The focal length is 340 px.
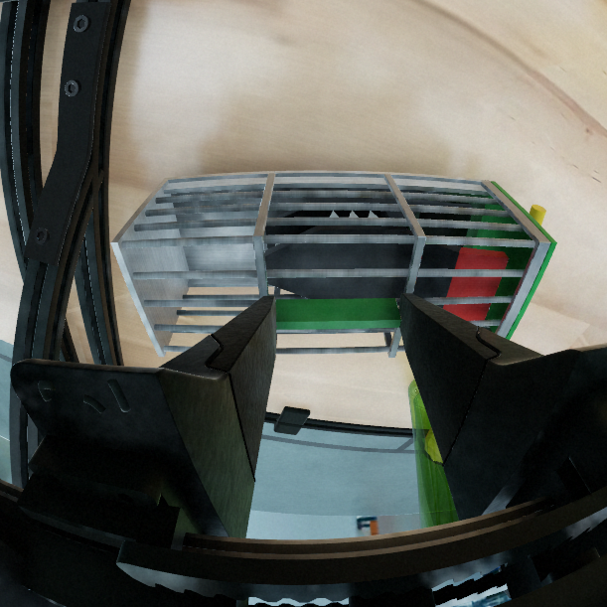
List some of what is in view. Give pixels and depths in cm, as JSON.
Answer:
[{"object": "cage", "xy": [211, 211], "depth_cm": 11.5}]

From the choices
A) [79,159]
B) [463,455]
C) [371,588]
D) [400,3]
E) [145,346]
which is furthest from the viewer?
[145,346]

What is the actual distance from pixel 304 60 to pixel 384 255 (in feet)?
0.314

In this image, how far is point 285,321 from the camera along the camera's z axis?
0.109 metres

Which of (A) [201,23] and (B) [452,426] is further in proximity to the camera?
(A) [201,23]

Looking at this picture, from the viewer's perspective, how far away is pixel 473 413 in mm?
66

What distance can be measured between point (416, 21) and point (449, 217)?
3.71 inches

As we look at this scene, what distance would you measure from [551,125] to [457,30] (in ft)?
0.255

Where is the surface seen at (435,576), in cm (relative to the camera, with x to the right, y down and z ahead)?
(1.4, 3.1, 2.7)

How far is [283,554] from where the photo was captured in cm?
3.8

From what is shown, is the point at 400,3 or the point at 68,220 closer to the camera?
the point at 400,3

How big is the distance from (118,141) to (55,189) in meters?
0.044

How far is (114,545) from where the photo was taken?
3.6 cm

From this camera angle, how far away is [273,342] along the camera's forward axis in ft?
0.325

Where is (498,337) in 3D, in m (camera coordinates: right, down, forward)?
(0.046, 0.009, 0.071)

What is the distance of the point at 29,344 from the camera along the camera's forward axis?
0.430 ft

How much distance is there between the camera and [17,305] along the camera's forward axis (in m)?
0.229

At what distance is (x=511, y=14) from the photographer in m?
0.097
